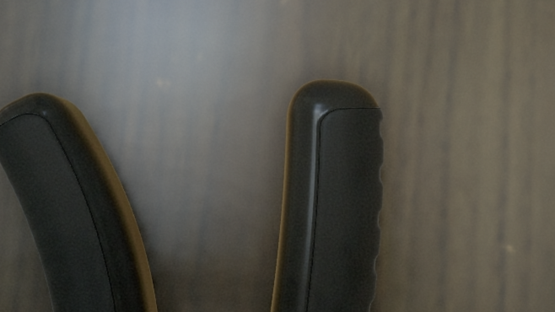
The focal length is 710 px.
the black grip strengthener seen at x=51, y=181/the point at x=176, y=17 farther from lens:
The point at x=176, y=17.
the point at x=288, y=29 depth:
17 centimetres.
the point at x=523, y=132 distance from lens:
17 centimetres.
